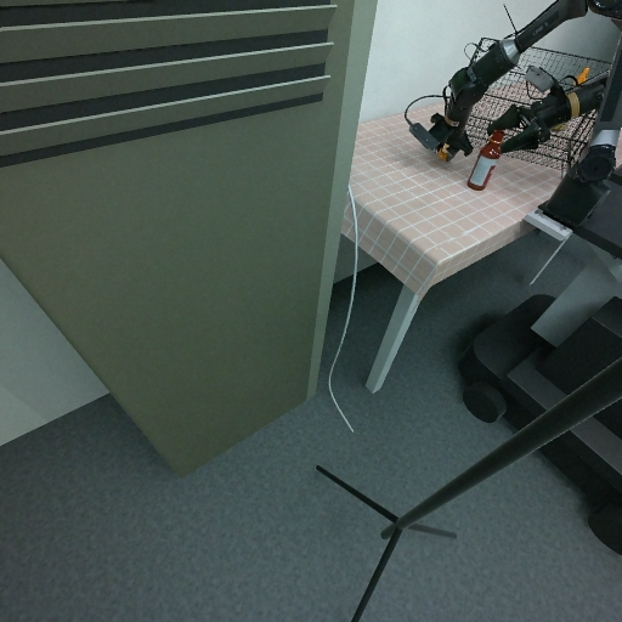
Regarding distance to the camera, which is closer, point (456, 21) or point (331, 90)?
point (331, 90)

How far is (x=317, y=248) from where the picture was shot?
29.02 inches

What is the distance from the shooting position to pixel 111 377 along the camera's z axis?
63.0 centimetres

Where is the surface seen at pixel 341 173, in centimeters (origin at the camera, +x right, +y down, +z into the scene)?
(5.6, -24.9, 63.2)

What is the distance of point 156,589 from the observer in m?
0.939

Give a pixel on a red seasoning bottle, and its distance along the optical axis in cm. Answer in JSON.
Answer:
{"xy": [486, 156], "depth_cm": 84.7}

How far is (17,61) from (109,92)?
7.1 cm

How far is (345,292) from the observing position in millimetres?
1685

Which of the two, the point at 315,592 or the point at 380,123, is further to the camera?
the point at 380,123

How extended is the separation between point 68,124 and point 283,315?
0.554 meters

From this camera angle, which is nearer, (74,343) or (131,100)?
(131,100)

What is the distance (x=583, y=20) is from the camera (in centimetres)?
149.9

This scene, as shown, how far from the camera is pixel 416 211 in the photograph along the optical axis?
2.737 feet

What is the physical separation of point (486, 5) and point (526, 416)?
53.12 inches

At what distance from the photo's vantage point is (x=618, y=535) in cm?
101.6

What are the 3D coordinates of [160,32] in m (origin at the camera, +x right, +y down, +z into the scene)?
(-0.145, -0.270, 0.339)

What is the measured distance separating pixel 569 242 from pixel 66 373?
244.1 centimetres

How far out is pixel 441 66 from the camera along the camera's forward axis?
46.87 inches
